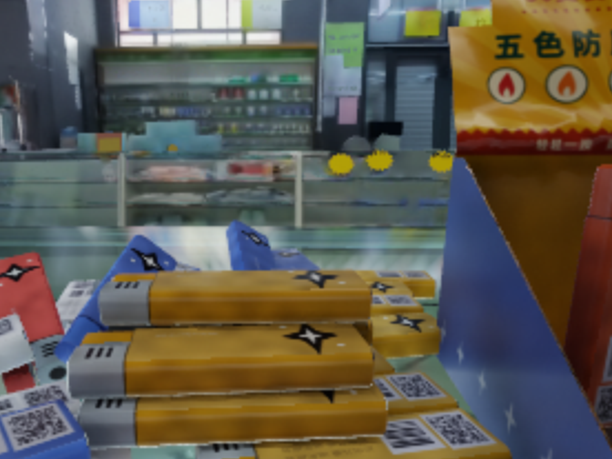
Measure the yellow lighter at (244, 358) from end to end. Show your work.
Real span ~ 8.1 cm
Edges: (66, 365), (372, 354)
Apparent span = sqrt((372 - 66)**2 + (365 - 354)**2) = 306 px
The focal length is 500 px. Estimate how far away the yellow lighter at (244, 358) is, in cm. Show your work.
Depth = focal length * real span / apparent span = 500 * 8.1 / 306 = 13.2 cm
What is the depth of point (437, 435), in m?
0.137
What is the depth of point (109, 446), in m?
0.130
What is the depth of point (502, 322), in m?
0.148
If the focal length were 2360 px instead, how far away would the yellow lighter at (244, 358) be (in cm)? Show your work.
Depth = focal length * real span / apparent span = 2360 * 8.1 / 306 = 62.5 cm
